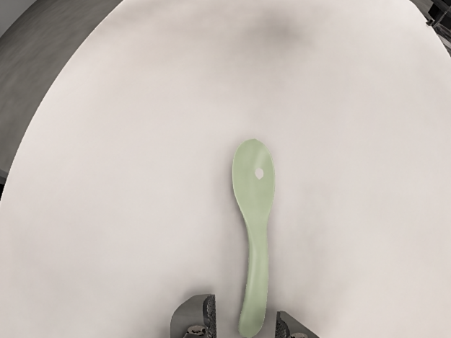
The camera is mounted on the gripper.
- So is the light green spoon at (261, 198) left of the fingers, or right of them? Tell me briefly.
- My answer: right.
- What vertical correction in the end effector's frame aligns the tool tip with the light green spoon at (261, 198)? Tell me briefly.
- Move 9.0 cm up.
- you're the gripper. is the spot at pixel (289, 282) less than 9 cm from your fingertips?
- Yes.
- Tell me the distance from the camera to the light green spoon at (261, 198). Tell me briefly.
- Its depth is about 16.9 cm.
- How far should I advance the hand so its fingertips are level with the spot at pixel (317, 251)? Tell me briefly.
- The spot at pixel (317, 251): 1.7 cm.
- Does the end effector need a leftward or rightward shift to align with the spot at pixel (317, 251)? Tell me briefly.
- Looks like right.
